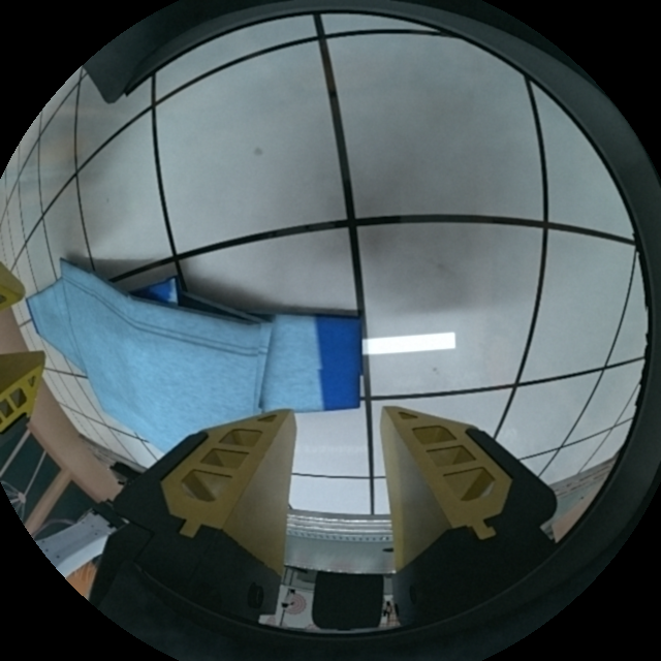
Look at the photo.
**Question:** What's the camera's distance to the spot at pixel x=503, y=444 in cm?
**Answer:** The camera is 15.7 centimeters from the spot at pixel x=503, y=444.

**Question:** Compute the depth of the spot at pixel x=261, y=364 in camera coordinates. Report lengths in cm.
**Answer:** Maybe 13.2 centimeters.

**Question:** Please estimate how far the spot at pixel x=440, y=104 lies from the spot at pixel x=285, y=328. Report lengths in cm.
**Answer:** My estimate is 13.3 centimeters.

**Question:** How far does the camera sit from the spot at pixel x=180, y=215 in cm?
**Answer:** The camera is 10.8 centimeters from the spot at pixel x=180, y=215.

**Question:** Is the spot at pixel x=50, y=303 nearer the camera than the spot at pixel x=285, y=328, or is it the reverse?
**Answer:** The spot at pixel x=285, y=328 is closest.

